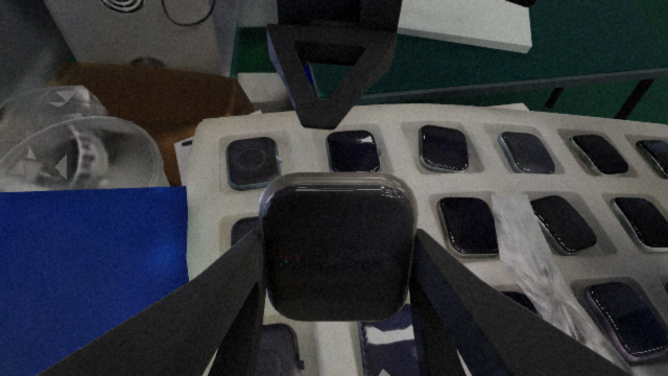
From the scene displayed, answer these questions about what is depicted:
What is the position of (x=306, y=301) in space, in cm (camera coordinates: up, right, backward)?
(-3.2, -0.8, -11.9)

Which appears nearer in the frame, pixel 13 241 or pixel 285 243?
pixel 285 243

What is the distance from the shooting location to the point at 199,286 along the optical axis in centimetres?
7.9

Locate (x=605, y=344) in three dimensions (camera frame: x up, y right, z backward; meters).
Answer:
(-0.091, 0.159, -0.249)

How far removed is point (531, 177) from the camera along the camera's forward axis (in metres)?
0.337

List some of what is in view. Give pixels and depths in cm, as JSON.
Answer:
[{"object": "clear round container", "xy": [126, 163], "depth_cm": 63.4}]

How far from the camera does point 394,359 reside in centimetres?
23.9

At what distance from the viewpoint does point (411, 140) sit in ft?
1.179

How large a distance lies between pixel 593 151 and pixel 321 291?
35.4cm

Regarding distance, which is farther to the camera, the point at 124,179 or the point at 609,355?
the point at 124,179

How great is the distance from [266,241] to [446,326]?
48mm

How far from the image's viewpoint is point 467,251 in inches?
11.23

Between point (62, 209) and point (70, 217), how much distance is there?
0.012 meters

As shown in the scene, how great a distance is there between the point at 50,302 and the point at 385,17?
29.4 cm

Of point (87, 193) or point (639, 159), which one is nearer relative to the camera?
point (87, 193)

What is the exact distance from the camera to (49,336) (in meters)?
0.287

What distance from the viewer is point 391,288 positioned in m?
0.116

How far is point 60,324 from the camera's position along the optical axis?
292 mm
